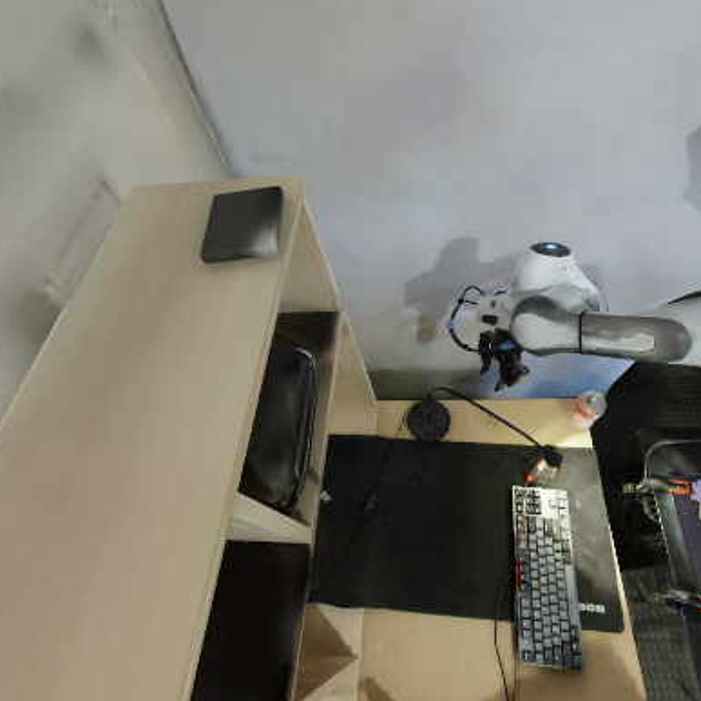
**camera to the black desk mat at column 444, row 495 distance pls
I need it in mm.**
1028

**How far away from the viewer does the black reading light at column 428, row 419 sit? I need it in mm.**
1100

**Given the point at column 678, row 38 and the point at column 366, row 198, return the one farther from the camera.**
point at column 366, row 198

